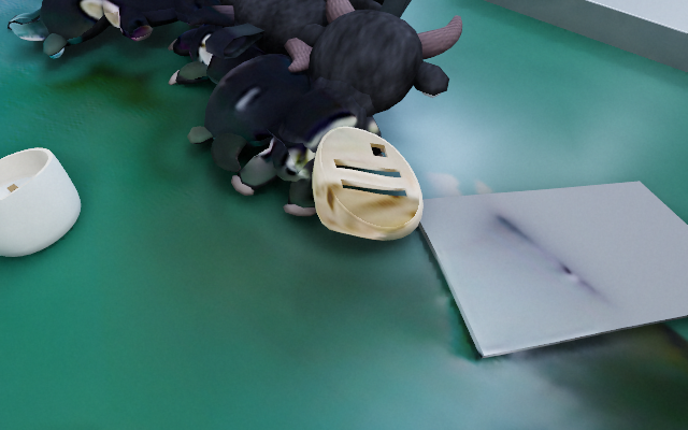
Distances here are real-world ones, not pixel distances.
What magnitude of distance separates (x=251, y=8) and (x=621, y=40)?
299 mm

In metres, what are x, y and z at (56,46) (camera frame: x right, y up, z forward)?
(-0.192, 0.113, 0.275)

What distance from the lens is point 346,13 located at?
0.24 m

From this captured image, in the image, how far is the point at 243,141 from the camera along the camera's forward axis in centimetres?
22.9

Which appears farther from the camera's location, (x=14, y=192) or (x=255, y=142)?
(x=255, y=142)

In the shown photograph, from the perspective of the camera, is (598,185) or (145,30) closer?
(598,185)

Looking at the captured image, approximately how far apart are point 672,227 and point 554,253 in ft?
0.25

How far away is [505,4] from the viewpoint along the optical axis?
0.37 metres

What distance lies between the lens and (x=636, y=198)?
238 millimetres

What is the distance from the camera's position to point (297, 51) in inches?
9.49

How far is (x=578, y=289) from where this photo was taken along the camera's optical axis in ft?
0.66

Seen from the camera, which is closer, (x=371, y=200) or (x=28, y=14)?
(x=371, y=200)

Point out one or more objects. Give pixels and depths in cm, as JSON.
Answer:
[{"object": "cream cap", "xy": [348, 216], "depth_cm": 18.8}, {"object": "toy animal", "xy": [248, 80], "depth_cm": 23.2}, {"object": "light grey slab", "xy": [515, 295], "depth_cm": 19.6}]

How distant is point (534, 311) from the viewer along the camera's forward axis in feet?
0.63

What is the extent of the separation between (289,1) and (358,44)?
61mm

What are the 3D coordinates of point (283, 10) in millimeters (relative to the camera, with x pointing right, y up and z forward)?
(-36, 122, 246)

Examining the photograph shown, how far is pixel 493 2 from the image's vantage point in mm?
375

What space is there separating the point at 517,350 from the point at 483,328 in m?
0.02
